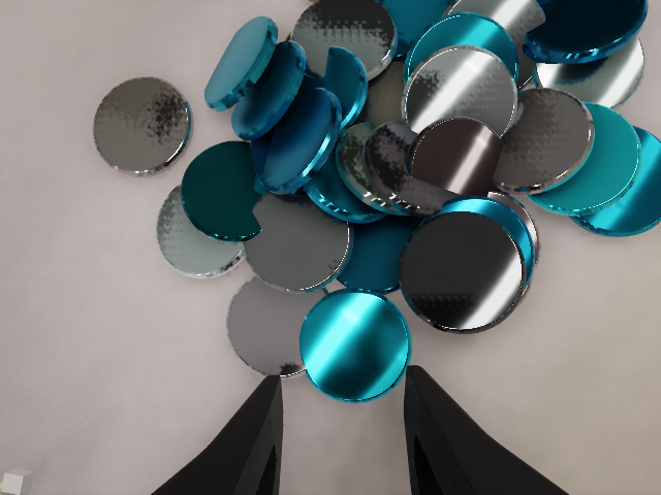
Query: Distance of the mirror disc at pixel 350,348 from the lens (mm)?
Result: 118 mm
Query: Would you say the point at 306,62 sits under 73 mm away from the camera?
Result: no
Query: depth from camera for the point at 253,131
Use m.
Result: 0.121 m
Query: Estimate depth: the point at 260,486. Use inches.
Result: 3.9 in
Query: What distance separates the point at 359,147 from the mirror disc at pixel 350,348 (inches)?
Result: 1.9 in
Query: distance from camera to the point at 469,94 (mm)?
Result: 119 mm
